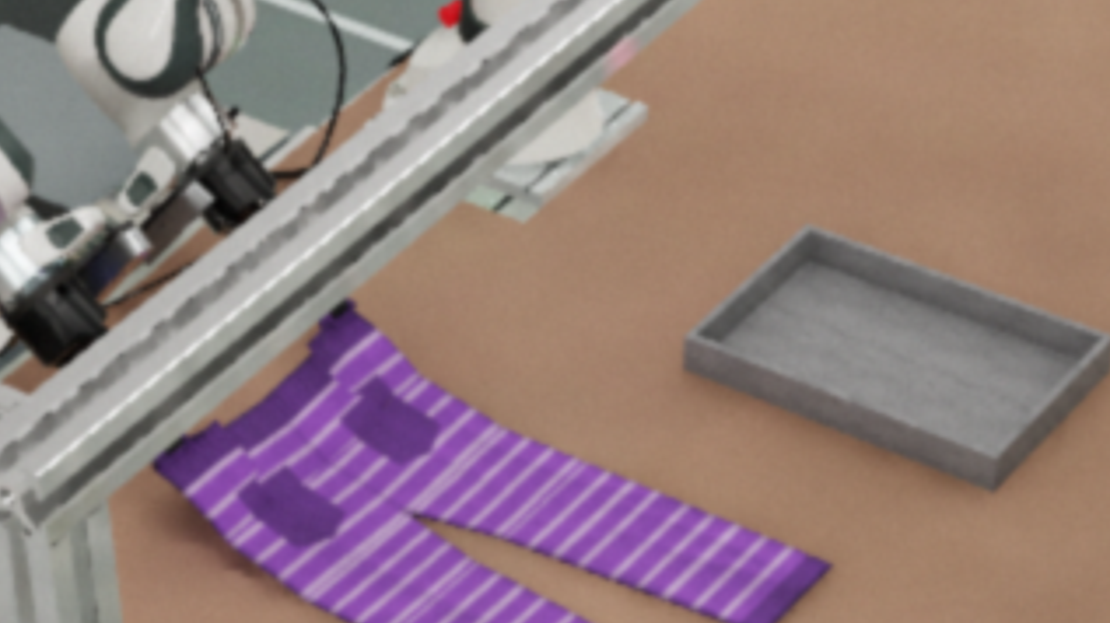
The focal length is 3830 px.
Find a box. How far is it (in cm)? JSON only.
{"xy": [789, 334], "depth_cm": 356.3}
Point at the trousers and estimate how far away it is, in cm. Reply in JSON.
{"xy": [358, 551], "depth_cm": 336.0}
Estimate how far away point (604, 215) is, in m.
3.733
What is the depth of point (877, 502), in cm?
338.0
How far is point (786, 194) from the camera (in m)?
3.741
